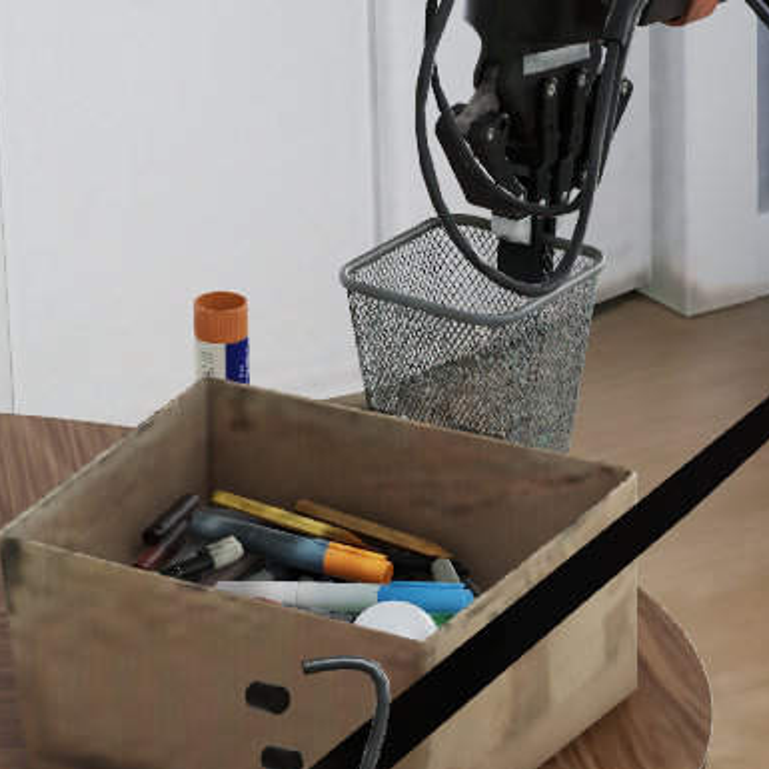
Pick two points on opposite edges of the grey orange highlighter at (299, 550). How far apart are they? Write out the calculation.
Real size ≈ 10.2 cm
Opposite edges: (189, 521), (393, 575)
Size in pixels = √((393 − 189)² + (575 − 521)²) = 211 px
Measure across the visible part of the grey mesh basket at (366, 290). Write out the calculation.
Real size ≈ 11.5 cm
Opposite edges: (349, 305), (584, 351)
Size in pixels = √((584 − 349)² + (351 − 305)²) = 239 px
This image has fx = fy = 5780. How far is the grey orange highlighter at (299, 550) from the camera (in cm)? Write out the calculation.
Depth = focal length × real size ÷ size in pixels = 5780 × 10.2 ÷ 211 = 279.4 cm
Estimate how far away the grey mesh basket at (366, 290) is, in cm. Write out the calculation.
Depth = focal length × real size ÷ size in pixels = 5780 × 11.5 ÷ 239 = 278.1 cm
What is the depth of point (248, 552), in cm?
268.3
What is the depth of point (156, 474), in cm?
268.7
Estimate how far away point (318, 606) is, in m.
2.63
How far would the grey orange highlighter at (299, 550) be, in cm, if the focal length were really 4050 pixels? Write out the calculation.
Depth = focal length × real size ÷ size in pixels = 4050 × 10.2 ÷ 211 = 195.8 cm
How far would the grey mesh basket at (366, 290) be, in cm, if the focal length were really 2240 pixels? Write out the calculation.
Depth = focal length × real size ÷ size in pixels = 2240 × 11.5 ÷ 239 = 107.8 cm
